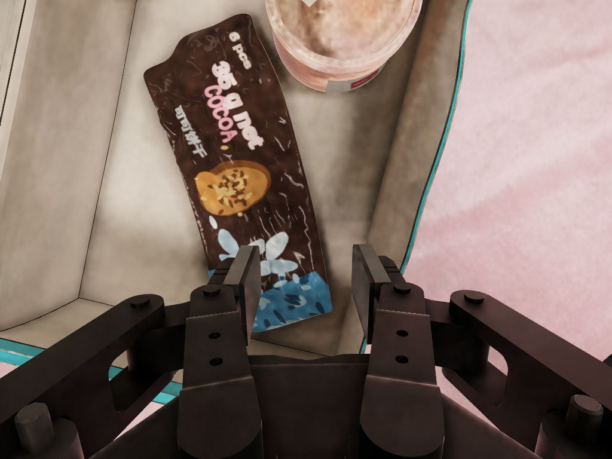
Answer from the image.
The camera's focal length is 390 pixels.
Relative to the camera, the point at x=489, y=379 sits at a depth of 105 millimeters.
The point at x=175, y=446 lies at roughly 64 millimeters from the camera.
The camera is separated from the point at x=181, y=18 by 268 millimeters.
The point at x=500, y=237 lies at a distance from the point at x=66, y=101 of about 295 millimeters.
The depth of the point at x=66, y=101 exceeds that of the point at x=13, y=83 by 36 millimeters.
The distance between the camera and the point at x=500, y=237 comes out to 291 millimeters.
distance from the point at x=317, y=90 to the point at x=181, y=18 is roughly 104 millimeters
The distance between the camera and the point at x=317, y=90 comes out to 275 millimeters.
